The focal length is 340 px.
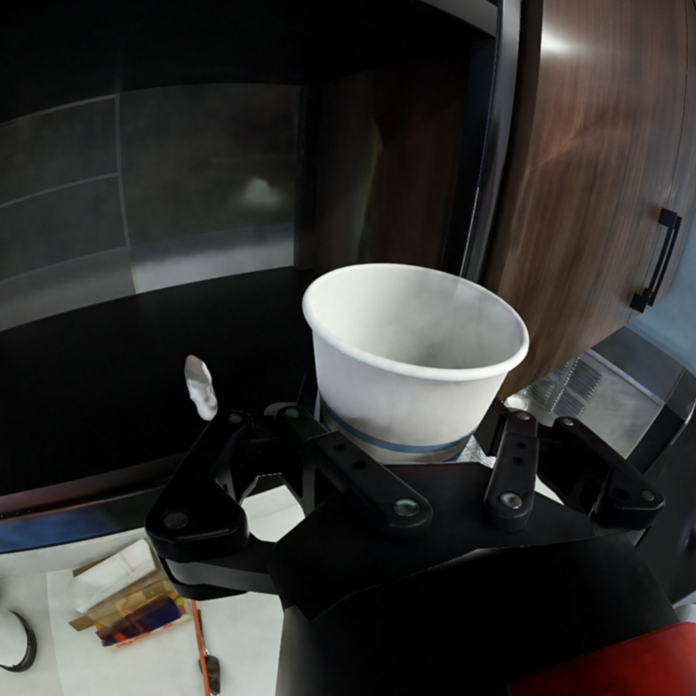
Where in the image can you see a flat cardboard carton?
(130, 594)

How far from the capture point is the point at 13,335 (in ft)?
1.023

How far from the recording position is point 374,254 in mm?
373

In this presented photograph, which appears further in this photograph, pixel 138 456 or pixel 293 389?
pixel 293 389

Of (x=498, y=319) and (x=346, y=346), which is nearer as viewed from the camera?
(x=346, y=346)

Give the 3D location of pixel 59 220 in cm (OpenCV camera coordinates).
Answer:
(-37.2, -16.5, 31.3)

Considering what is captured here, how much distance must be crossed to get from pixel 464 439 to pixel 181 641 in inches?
32.84

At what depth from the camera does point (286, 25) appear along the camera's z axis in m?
0.157

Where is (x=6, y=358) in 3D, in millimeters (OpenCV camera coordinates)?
(-415, 12, 272)

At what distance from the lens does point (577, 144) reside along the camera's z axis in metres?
0.206

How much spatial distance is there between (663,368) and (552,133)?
1019 mm

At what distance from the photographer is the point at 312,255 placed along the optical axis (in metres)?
0.511

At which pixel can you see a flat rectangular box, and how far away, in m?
(130, 620), 0.478 m

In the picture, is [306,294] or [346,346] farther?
[306,294]

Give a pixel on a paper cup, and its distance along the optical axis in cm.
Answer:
[402, 349], 18.0 cm

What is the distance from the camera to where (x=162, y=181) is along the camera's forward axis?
366 mm

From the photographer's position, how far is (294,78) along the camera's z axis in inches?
13.03

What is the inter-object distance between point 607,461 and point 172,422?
268mm

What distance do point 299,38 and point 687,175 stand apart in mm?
931

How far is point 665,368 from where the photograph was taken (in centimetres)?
74.6

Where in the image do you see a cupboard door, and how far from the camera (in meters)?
(684, 181), 0.469 meters

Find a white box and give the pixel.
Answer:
(81, 590)
